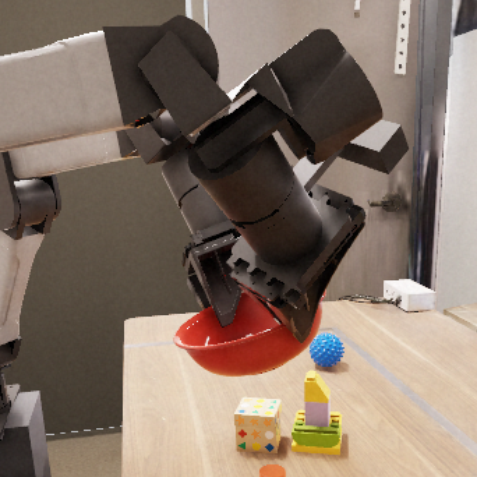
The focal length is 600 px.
the patterned cube at pixel (255, 431)_width ... 6.2 centimeters
camera range to the patterned cube at pixel (255, 431) ... 81.6 centimeters
